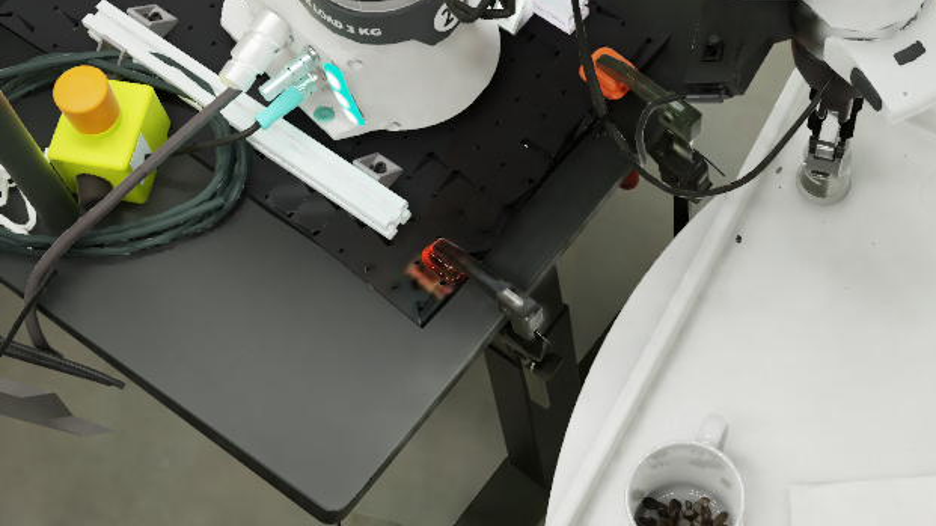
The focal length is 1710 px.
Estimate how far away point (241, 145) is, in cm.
129.9
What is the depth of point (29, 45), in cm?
137.1
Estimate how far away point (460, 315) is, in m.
1.250
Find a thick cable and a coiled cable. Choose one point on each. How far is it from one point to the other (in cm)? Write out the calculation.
Thick cable: at (62, 244), depth ≈ 123.8 cm
Coiled cable: at (241, 178), depth ≈ 129.1 cm
Gap in the image plane ≈ 12.9 cm
Depth gap = 129.1 - 123.8 = 5.3 cm
Total distance = √(gap in the image plane² + depth gap²) = √(12.9² + 5.3²) = 13.9 cm
